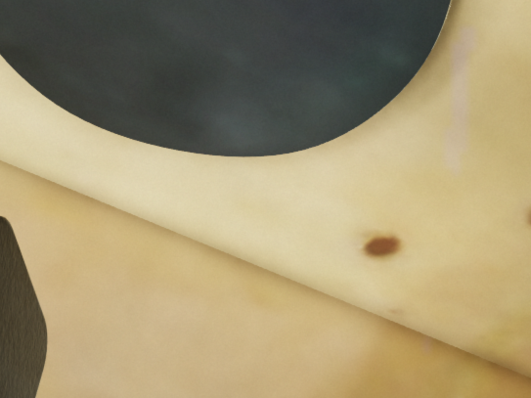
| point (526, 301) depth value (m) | 0.37 |
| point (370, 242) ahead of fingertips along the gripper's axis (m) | 0.17 |
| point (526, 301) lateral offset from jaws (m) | right: 0.08 |
